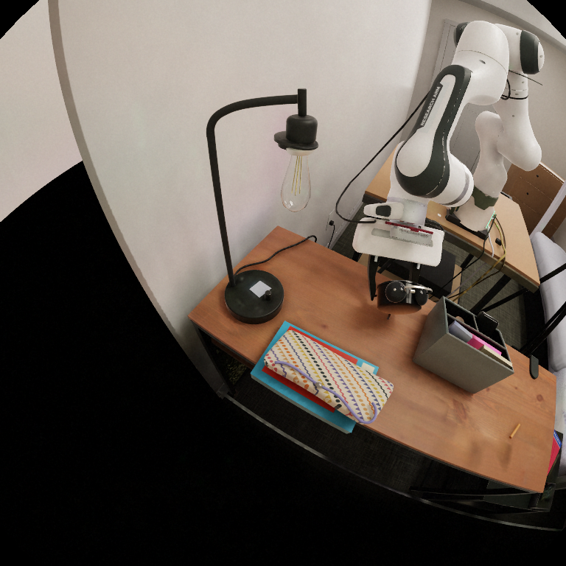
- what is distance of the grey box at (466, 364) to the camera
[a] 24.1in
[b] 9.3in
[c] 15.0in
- [c] 15.0in
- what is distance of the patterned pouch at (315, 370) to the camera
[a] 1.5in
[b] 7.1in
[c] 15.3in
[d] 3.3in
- [c] 15.3in
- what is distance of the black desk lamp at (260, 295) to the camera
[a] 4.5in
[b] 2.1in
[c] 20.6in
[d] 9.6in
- [c] 20.6in
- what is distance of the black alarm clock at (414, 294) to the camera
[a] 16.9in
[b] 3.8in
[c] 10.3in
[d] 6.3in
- [a] 16.9in
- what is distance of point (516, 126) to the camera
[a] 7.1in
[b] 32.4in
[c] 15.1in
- [c] 15.1in
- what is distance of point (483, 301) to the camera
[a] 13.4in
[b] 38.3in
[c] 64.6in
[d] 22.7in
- [b] 38.3in
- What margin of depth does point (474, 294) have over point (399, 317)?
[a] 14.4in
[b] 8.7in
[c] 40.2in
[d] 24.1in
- [c] 40.2in
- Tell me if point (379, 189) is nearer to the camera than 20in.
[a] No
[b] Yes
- [a] No
